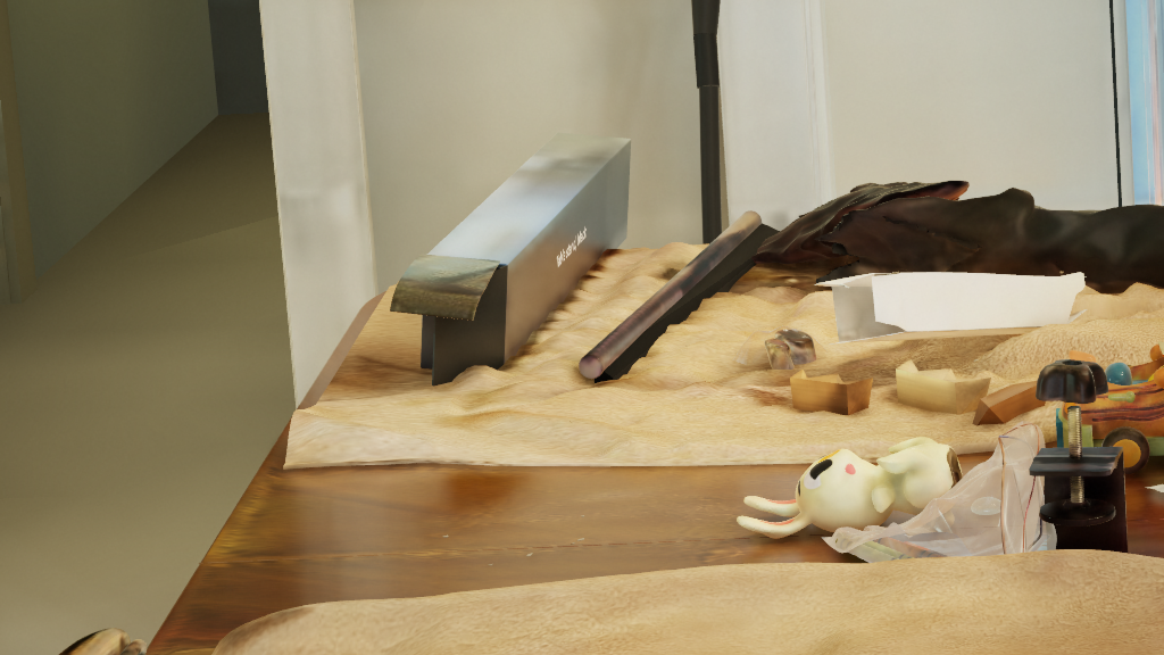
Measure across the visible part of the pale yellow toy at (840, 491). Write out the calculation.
Real size ≈ 13.1 cm
Edge pixels: (750, 506), (961, 472)
Apparent size = √((961 - 750)² + (506 - 472)²) = 214 px
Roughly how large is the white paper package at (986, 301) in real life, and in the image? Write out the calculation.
Real size ≈ 16.6 cm
Edge pixels: (834, 309), (1075, 297)
Apparent size = √((1075 - 834)² + (309 - 297)²) = 241 px
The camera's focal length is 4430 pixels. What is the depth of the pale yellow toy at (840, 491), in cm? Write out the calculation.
Depth = focal length × real size / apparent size = 4430 × 13.1 / 214 = 271.2 cm
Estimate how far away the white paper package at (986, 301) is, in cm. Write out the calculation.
Depth = focal length × real size / apparent size = 4430 × 16.6 / 241 = 305.1 cm
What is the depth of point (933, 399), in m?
2.869
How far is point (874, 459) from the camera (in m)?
2.784
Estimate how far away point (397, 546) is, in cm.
269.0
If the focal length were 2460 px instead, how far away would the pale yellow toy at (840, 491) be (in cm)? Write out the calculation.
Depth = focal length × real size / apparent size = 2460 × 13.1 / 214 = 150.6 cm
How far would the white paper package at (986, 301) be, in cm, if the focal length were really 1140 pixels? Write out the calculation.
Depth = focal length × real size / apparent size = 1140 × 16.6 / 241 = 78.5 cm
